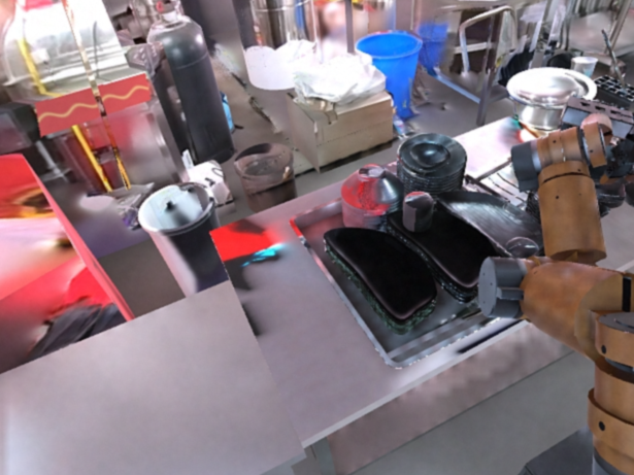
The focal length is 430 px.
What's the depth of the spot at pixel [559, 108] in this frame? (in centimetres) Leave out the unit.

144.6

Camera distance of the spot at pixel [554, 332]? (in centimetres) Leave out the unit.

52.5

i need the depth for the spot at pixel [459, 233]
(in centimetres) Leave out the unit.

110.1

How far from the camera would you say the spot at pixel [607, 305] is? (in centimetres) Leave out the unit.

45.7

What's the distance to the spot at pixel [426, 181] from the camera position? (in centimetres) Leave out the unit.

118.2

